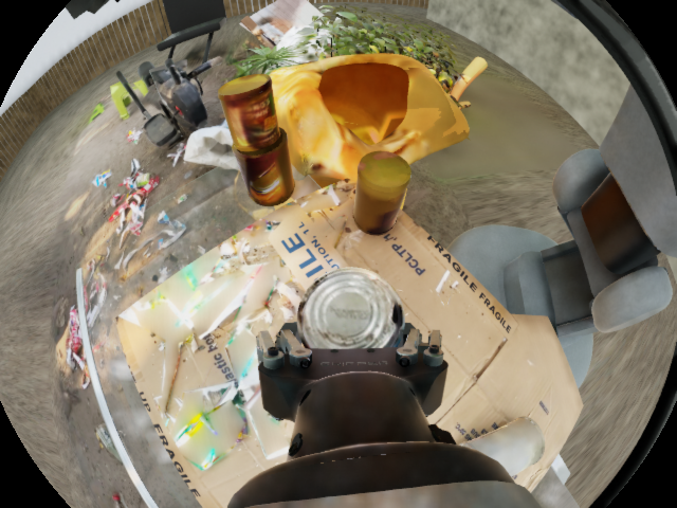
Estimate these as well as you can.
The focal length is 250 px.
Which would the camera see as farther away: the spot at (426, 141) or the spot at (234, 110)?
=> spot at (426, 141)
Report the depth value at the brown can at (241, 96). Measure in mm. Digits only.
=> 239
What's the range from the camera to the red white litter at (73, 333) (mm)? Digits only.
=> 660
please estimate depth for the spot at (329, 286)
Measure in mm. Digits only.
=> 191
